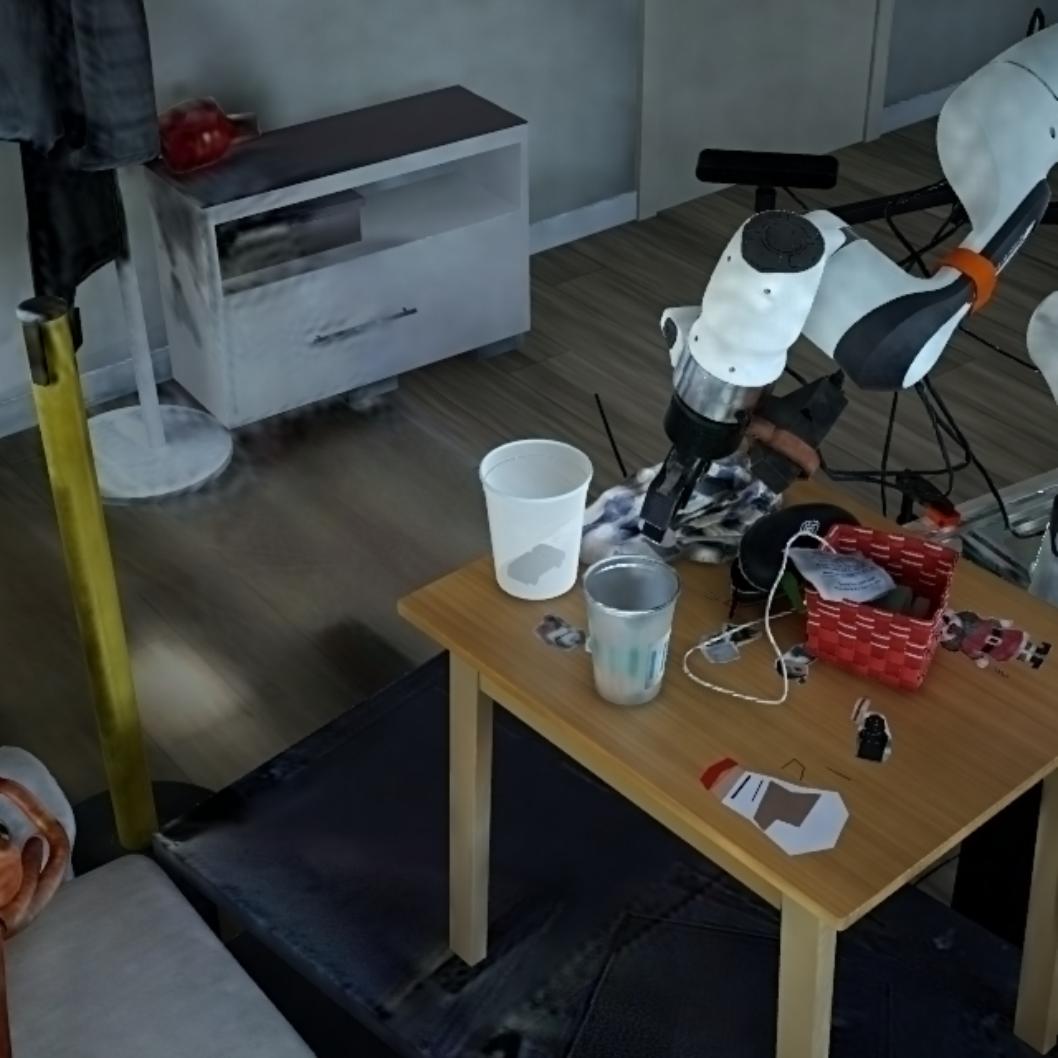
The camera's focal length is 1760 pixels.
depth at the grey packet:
1.71 meters.
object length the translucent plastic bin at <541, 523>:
0.17 meters.
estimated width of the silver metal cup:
0.08 meters.
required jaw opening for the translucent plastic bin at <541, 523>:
0.10 meters.
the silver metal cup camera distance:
1.63 meters.
